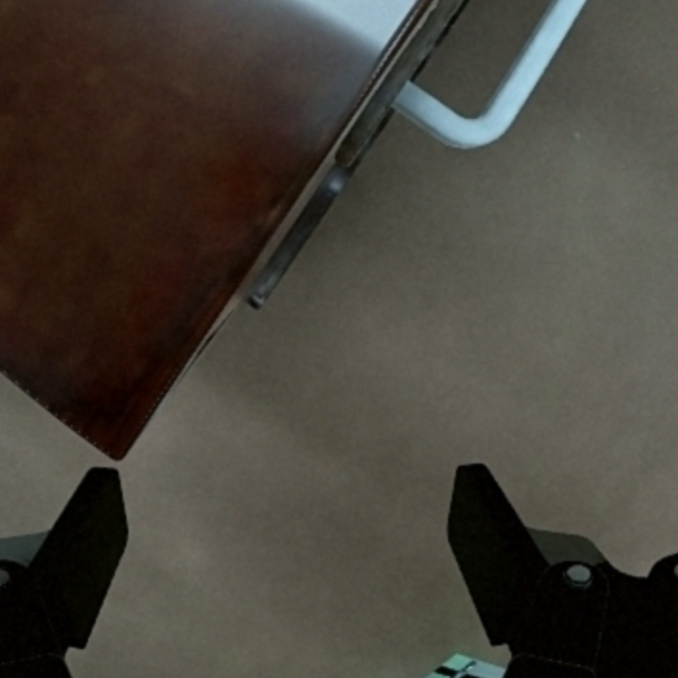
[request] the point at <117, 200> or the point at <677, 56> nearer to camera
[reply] the point at <117, 200>
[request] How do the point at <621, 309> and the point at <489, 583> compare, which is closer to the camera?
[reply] the point at <489, 583>
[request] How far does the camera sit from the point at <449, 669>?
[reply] 405 millimetres
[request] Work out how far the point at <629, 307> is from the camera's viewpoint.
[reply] 299 millimetres
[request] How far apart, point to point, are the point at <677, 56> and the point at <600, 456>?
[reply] 262 millimetres
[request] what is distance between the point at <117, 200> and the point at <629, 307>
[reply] 310 millimetres
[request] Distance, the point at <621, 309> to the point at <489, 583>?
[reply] 259 millimetres
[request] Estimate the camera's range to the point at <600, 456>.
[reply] 329 millimetres
